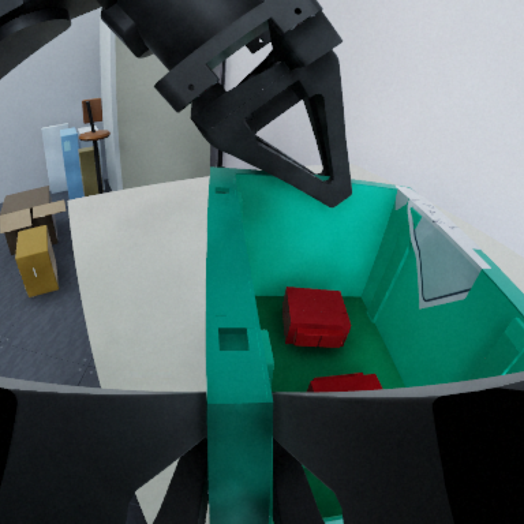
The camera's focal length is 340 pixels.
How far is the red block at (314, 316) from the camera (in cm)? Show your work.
Actual size ≈ 3.6 cm
Opposite edges: (282, 315), (349, 319)
Size in the image = √((349 - 282)² + (319 - 315)²) = 67 px
Distance from the camera = focal length × actual size / size in the image = 340 × 3.6 / 67 = 18.3 cm
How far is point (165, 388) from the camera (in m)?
0.287
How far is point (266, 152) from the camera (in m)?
0.146
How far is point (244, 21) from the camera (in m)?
0.092
